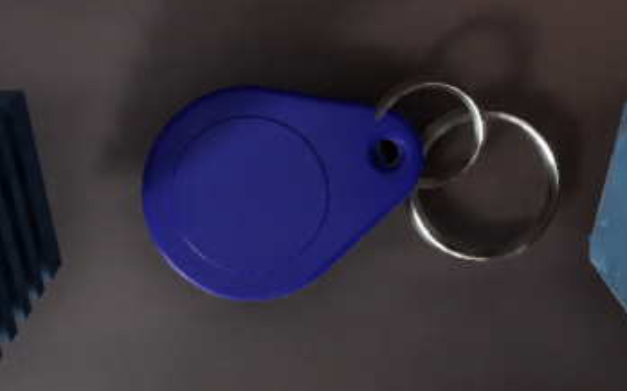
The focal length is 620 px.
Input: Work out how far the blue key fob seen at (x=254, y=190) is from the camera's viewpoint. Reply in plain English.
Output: Estimated at 85mm.
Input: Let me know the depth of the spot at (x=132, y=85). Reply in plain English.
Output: That's 89mm.
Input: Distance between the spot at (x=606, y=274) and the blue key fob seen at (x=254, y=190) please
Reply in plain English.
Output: Estimated: 47mm.
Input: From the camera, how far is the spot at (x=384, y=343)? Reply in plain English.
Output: The camera is 93mm from the spot at (x=384, y=343).
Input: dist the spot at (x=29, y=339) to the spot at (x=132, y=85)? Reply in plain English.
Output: approx 41mm
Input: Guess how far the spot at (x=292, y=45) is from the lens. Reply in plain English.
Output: 89mm from the camera.
